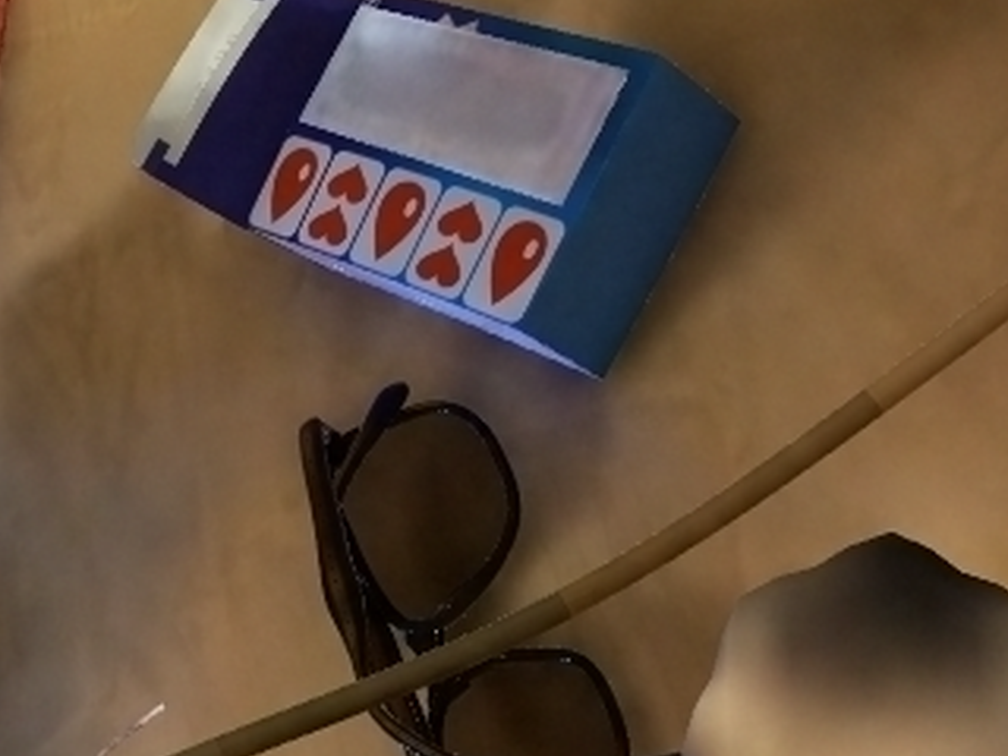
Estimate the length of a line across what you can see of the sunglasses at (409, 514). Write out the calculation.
Real size ≈ 5.7 cm
Edge pixels: (366, 412), (455, 623)
Size in pixels = sqrt((455 - 366)^2 + (623 - 412)^2) = 229 px
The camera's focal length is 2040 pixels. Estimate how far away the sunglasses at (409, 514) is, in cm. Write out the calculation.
Distance from the camera = focal length * real size / size in pixels = 2040 * 5.7 / 229 = 50.8 cm
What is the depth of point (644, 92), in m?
0.465
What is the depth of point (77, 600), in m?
0.561
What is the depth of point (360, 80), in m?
0.524
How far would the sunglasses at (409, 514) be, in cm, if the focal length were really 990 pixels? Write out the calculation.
Distance from the camera = focal length * real size / size in pixels = 990 * 5.7 / 229 = 24.6 cm
